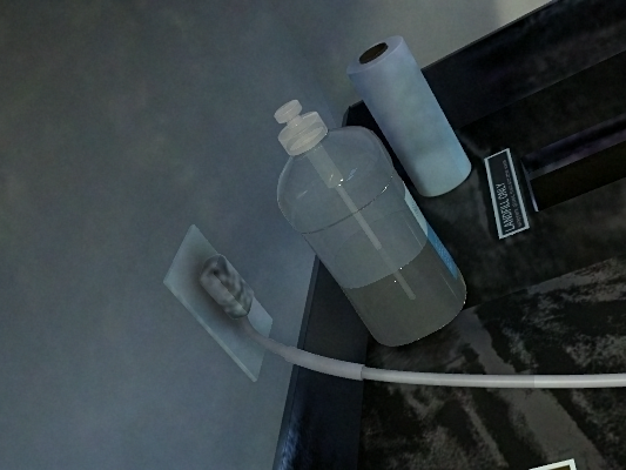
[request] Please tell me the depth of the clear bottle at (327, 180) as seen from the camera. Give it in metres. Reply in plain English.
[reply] The depth at the clear bottle at (327, 180) is 0.560 m.
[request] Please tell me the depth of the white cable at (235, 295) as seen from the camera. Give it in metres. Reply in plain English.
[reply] The depth at the white cable at (235, 295) is 0.489 m.
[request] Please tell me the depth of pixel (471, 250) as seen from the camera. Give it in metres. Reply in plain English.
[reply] The depth at pixel (471, 250) is 0.710 m.
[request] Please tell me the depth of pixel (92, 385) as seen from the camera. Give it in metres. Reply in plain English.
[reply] The depth at pixel (92, 385) is 0.368 m.
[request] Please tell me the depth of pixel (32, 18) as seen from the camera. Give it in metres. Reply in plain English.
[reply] The depth at pixel (32, 18) is 0.445 m.
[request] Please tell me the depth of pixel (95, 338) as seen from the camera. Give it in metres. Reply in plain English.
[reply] The depth at pixel (95, 338) is 0.383 m.
